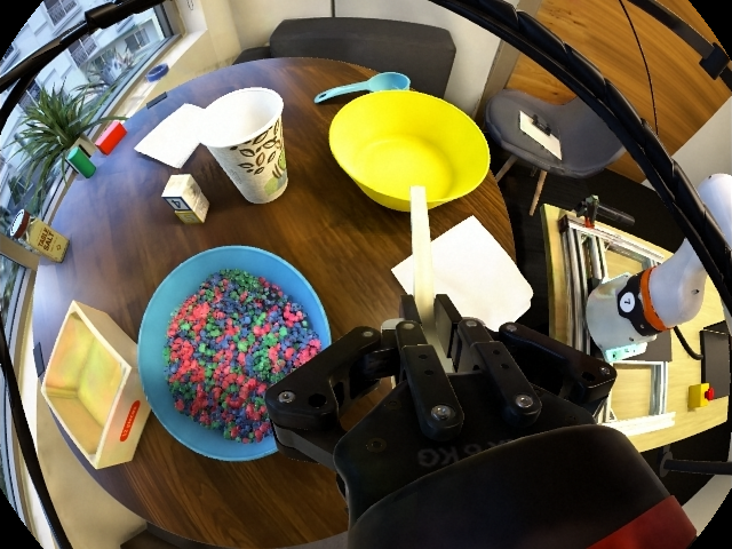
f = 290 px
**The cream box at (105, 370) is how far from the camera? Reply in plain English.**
Close to 23.6 cm.

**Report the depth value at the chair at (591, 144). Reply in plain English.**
Close to 112.0 cm.

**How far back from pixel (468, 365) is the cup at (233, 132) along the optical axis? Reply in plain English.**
Roughly 16.8 cm farther from the camera.

